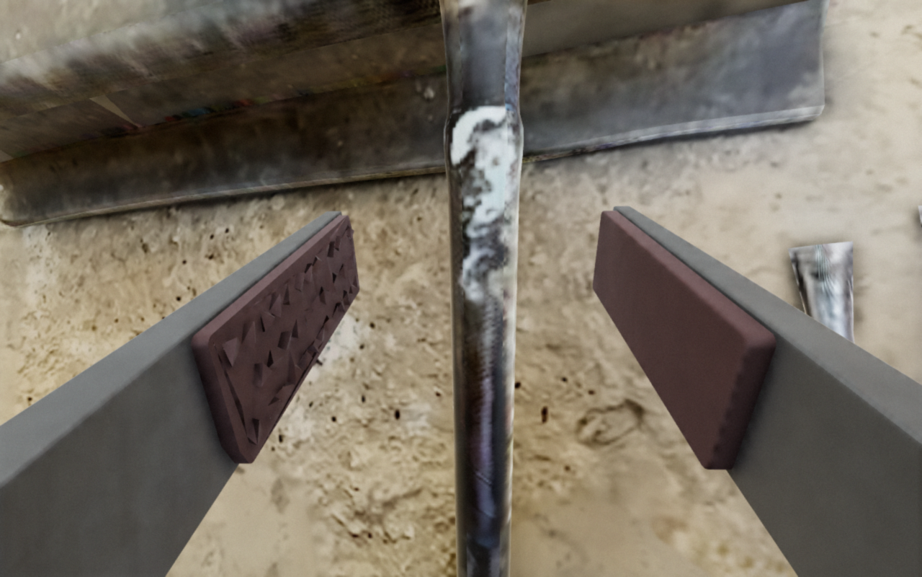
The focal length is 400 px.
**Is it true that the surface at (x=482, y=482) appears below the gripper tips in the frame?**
Yes.

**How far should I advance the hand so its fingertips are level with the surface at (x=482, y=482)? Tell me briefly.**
I'd say 10 mm.

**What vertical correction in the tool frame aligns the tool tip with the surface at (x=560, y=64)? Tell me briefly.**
Offset is 48 mm up.

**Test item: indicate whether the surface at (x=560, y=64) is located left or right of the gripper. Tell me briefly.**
Right, that's it.

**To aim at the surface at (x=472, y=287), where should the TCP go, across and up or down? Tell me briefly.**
The move is 1 mm left and 19 mm down.

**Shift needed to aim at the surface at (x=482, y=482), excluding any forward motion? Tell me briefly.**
Correction is 4 mm right and 90 mm down.

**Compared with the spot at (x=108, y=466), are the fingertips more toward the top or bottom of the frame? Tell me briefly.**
The fingertips are closer to the top edge than the spot at (x=108, y=466).

